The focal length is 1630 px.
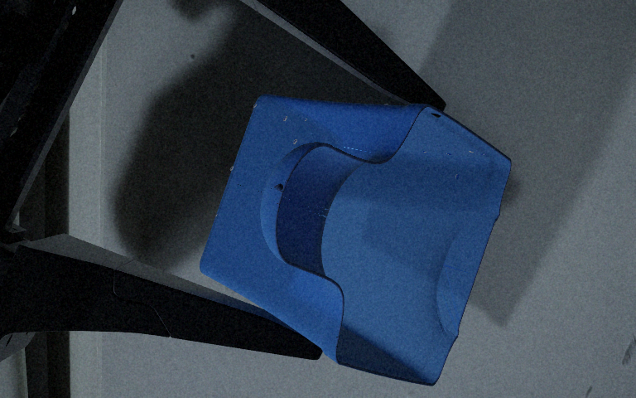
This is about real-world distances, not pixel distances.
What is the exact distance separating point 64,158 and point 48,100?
15.2 centimetres

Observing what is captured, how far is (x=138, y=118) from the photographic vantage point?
1.560 feet

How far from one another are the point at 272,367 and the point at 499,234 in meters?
0.07

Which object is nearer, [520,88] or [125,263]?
[125,263]

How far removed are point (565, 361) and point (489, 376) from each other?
0.02 m

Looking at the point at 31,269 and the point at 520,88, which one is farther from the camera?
the point at 520,88

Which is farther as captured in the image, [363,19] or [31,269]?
[363,19]

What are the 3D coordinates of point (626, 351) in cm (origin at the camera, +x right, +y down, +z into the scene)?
(8.3, 4.1, 43.7)

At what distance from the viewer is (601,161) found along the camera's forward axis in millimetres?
442

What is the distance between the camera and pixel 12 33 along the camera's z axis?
0.37 m

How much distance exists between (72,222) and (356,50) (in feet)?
0.58

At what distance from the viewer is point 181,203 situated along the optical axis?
18.38 inches

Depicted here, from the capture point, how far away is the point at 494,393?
44.3 centimetres

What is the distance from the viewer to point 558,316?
0.44 meters

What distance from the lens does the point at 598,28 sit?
445 millimetres

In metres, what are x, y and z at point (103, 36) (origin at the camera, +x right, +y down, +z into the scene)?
(-0.050, -0.038, 0.377)

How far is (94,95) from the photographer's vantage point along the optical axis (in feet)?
1.67

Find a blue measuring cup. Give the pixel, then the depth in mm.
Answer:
[332,235], 427 mm
